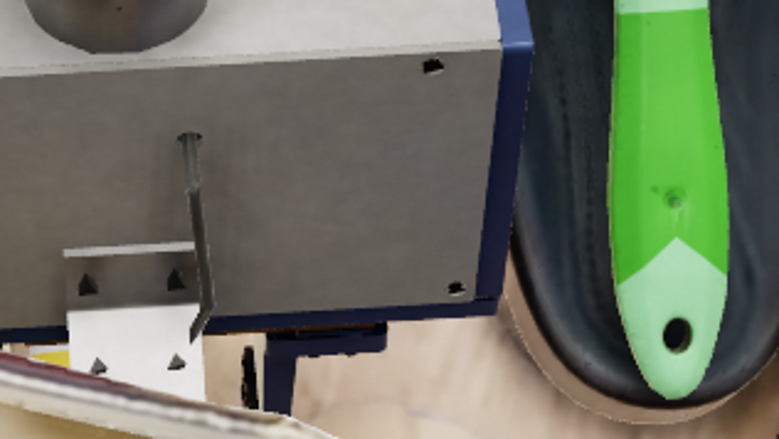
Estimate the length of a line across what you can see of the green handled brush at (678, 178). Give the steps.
Actual size ≈ 2.8 cm
Opposite edges: (609, 178), (727, 178)
Apparent size = 727 − 609 = 118 px
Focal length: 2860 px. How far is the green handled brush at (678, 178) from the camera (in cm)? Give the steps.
Distance = focal length × actual size / apparent size = 2860 × 2.8 / 118 = 67.9 cm
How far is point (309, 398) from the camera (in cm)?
71.9
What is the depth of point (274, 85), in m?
0.537
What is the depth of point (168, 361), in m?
0.584
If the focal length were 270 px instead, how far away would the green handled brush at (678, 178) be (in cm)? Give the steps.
Distance = focal length × actual size / apparent size = 270 × 2.8 / 118 = 6.4 cm
